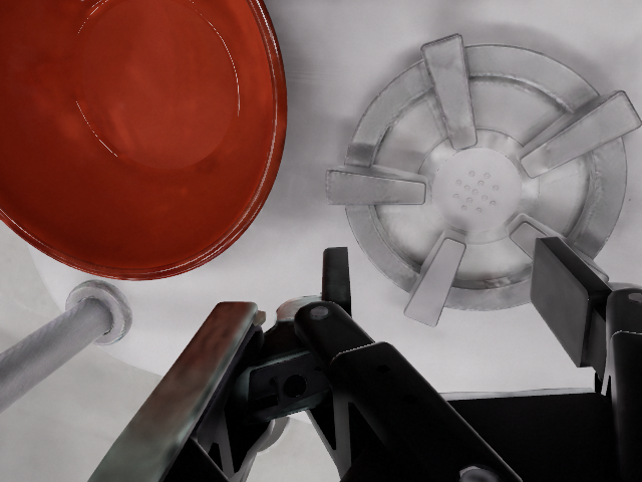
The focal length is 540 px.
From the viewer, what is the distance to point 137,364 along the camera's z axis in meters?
0.36

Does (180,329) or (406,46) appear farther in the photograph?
(180,329)

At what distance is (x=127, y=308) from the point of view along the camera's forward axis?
1.128 ft

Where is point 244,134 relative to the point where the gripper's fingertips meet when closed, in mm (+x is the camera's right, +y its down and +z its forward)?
(-72, -57, 82)

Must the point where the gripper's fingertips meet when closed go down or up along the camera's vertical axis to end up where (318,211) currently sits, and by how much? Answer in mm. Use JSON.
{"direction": "up", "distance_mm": 23}

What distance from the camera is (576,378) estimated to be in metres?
0.29

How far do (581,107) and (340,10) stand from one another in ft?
0.39

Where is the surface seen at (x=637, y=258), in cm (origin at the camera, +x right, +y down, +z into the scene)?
(15.5, 0.9, 26.6)

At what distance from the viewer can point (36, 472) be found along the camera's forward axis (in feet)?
3.59

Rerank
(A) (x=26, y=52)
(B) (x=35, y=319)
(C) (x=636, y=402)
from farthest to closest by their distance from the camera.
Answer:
(B) (x=35, y=319), (A) (x=26, y=52), (C) (x=636, y=402)

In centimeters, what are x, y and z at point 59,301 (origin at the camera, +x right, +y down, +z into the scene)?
(-17.2, 4.0, 35.9)

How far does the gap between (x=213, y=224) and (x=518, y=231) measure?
13.9cm

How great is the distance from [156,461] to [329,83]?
0.22m

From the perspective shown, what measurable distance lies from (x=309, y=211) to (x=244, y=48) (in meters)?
0.09

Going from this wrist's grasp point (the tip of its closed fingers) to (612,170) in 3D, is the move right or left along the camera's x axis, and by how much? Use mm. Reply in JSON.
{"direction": "right", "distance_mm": 95}

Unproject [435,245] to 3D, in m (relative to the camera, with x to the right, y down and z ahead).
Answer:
(0.058, 0.002, 0.275)

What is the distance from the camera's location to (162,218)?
0.27m

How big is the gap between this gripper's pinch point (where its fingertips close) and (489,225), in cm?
10.3

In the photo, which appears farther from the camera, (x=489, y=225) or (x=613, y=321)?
(x=489, y=225)

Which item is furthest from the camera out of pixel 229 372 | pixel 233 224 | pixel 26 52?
pixel 26 52

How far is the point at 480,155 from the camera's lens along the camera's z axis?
0.25m

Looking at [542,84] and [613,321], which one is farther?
[542,84]

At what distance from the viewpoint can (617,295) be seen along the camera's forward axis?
122 mm

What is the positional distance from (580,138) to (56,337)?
283mm

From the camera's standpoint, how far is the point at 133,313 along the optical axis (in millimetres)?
348

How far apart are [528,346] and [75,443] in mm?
999

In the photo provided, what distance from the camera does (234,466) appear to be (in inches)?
4.42
